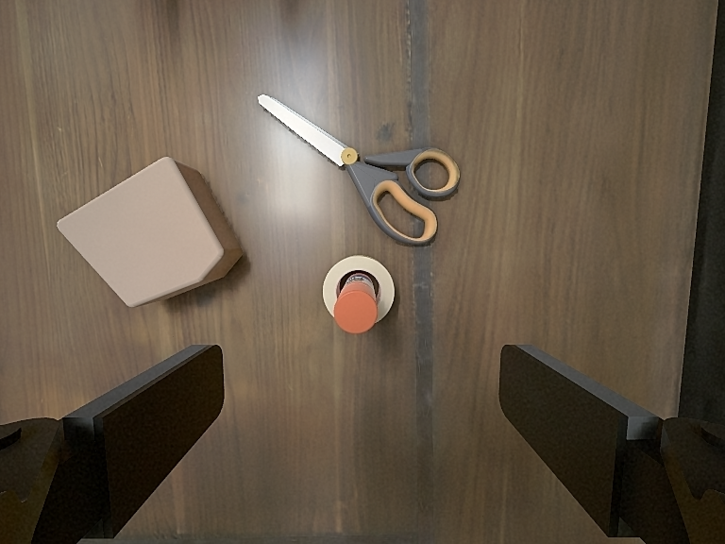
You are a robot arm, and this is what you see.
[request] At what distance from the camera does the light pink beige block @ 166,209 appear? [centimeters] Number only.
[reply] 21.7
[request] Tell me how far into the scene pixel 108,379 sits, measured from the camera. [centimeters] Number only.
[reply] 27.2
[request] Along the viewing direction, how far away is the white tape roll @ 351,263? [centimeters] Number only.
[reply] 23.2
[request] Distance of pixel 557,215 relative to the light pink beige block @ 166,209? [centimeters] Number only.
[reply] 34.7
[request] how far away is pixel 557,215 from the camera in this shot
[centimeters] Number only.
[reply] 25.4
